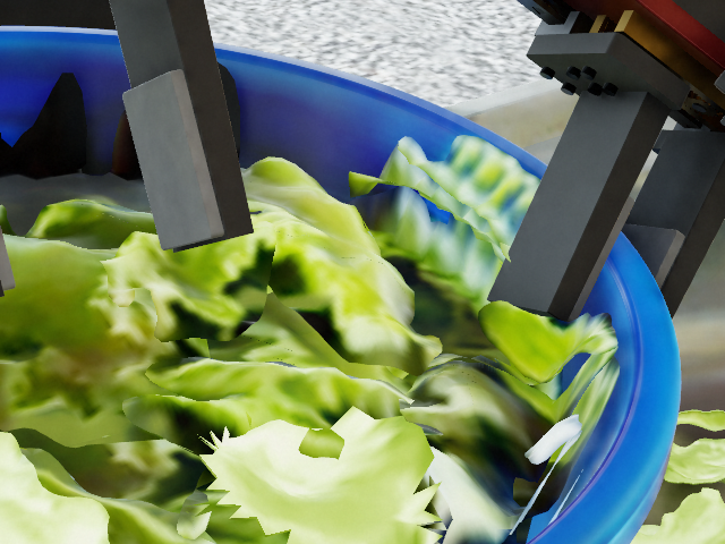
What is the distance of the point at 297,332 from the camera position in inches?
18.40

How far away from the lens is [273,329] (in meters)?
0.468

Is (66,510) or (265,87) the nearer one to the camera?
(66,510)

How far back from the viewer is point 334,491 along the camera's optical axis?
36.3 centimetres

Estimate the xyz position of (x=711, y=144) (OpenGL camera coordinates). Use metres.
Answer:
(0.092, 0.034, -0.466)

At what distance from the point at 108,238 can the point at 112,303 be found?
0.141 feet

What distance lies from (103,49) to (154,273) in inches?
5.99

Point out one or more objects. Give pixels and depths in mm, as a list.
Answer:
- lettuce leaf (271, 482): 361 mm

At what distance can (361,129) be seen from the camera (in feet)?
1.734

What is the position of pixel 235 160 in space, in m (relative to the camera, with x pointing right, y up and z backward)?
(-0.027, 0.024, -0.374)

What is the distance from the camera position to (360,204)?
1.734ft

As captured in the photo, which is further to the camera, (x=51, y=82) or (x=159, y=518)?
(x=51, y=82)

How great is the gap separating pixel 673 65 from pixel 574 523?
143mm

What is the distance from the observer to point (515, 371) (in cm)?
43.0

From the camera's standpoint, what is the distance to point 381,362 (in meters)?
0.401

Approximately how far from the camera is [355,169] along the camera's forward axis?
53.1 centimetres

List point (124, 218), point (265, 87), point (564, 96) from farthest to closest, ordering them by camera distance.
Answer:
point (564, 96), point (265, 87), point (124, 218)

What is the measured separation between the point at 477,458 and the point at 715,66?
123 mm
